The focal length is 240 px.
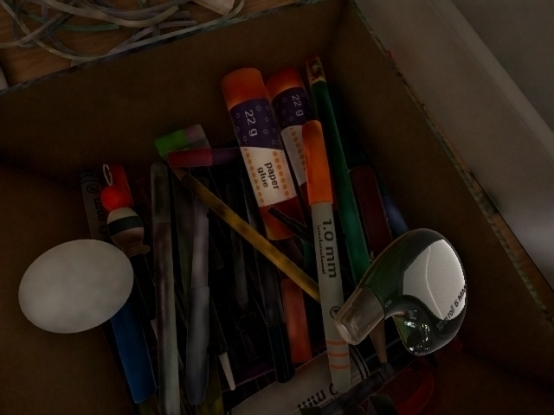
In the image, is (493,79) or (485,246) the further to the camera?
(493,79)

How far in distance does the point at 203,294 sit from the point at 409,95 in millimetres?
148

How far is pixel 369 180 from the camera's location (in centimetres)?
14.0

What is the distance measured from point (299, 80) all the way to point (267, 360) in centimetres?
17.6

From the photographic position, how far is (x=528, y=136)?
17.7cm

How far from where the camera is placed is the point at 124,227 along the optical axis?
0.129 m

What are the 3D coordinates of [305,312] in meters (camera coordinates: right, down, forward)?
(0.016, 0.060, 0.139)

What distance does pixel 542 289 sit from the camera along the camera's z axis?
0.212m

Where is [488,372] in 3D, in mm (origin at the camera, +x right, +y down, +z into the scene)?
(121, 95, 140)

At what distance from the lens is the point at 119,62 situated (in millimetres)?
106

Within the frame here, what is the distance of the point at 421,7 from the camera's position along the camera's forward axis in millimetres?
201

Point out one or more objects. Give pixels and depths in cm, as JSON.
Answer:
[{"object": "blue marker", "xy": [137, 374], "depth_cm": 11.7}, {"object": "grey pen", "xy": [196, 323], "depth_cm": 13.0}, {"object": "glue stick", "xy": [270, 151], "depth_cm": 14.1}, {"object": "red-orange stick", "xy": [298, 309], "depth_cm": 13.9}]

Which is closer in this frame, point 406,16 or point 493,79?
point 493,79

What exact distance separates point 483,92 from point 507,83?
14 mm

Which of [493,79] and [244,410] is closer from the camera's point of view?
[244,410]

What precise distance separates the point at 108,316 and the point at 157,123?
0.359ft

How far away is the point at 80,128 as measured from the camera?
0.420ft

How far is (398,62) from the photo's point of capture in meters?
0.245
